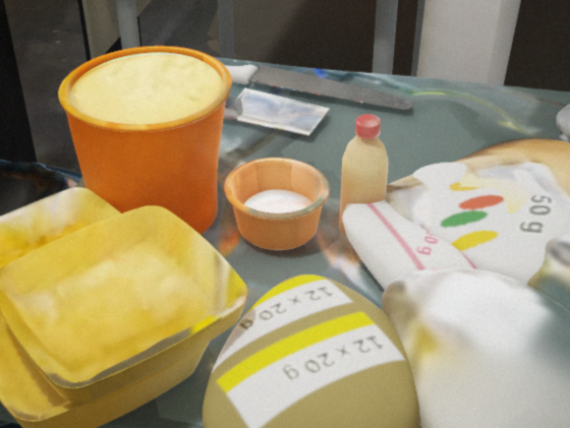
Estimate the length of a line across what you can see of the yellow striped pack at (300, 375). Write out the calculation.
True size ≈ 19.2 cm
Opposite edges: (210, 375), (412, 375)
Size in pixels = 412 - 210 = 202 px
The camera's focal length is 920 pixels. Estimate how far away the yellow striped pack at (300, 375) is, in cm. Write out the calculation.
Distance = focal length · true size / size in pixels = 920 · 19.2 / 202 = 87.4 cm
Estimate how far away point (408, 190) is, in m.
1.113
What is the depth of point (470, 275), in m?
0.961
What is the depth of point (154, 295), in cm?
95.6
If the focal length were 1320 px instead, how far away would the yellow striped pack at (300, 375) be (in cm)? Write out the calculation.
Distance = focal length · true size / size in pixels = 1320 · 19.2 / 202 = 125.5 cm
